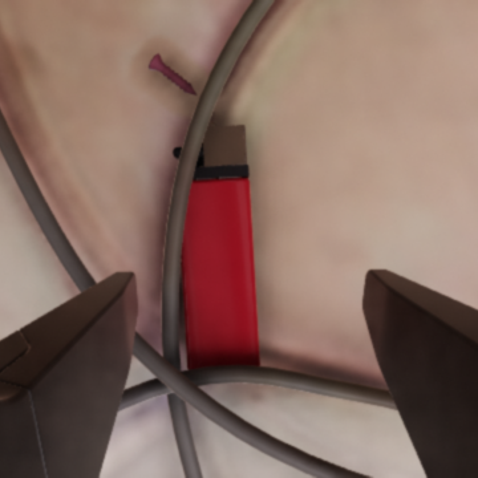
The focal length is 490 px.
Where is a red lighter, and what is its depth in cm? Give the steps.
Location: (211, 267)
Edges: (182, 246), (253, 242)
Size in the image = sqrt((253 - 182)**2 + (246 - 242)**2) = 71 px
Real size ~ 2.3 cm
Depth = focal length * real size / size in the image = 490 * 2.3 / 71 = 15.9 cm
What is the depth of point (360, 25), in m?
0.166
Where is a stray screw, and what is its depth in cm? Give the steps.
Location: (178, 80)
Edges: (152, 59), (187, 92)
Size in the image = sqrt((187 - 152)**2 + (92 - 59)**2) = 48 px
Real size ~ 1.5 cm
Depth = focal length * real size / size in the image = 490 * 1.5 / 48 = 15.3 cm
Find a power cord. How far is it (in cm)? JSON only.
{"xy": [169, 365], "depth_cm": 14.3}
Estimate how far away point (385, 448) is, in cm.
16.7
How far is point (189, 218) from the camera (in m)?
0.156
